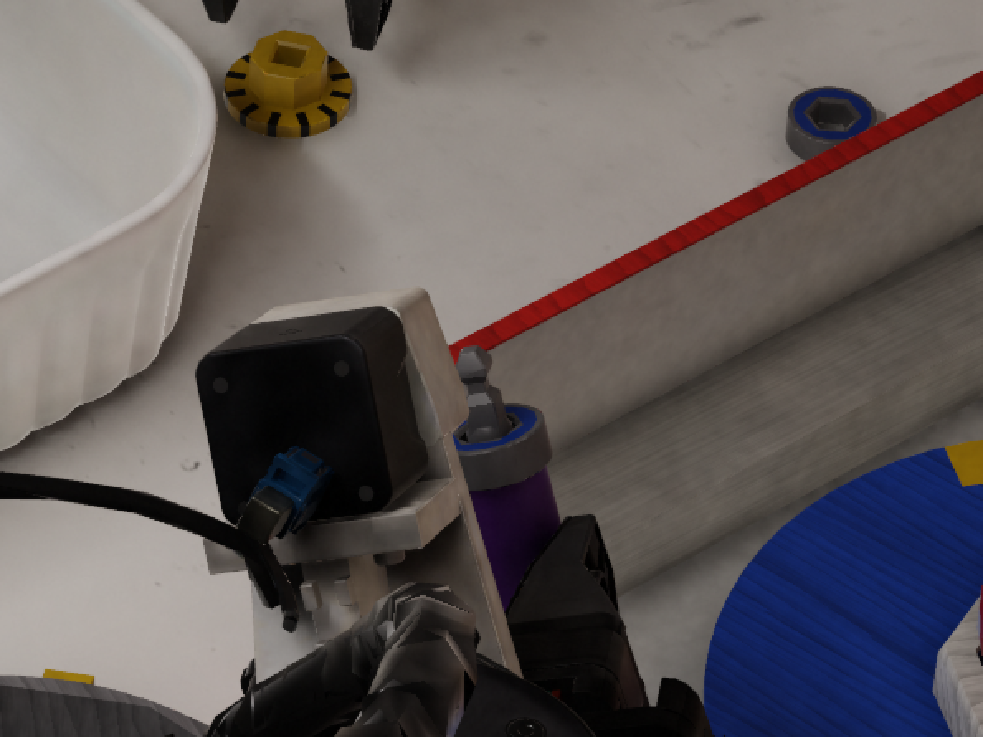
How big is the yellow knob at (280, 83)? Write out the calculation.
Actual size ≈ 2.7 cm
Edges: (249, 53), (327, 130)
Apparent size = √((327 - 249)² + (130 - 53)²) = 110 px
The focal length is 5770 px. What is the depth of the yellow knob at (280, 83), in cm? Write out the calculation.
Depth = focal length · actual size / apparent size = 5770 · 2.7 / 110 = 141.6 cm
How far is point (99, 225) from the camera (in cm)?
139.1
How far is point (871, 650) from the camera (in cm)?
125.4
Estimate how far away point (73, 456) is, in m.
1.34
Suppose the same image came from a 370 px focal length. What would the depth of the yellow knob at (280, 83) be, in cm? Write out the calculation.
Depth = focal length · actual size / apparent size = 370 · 2.7 / 110 = 9.1 cm
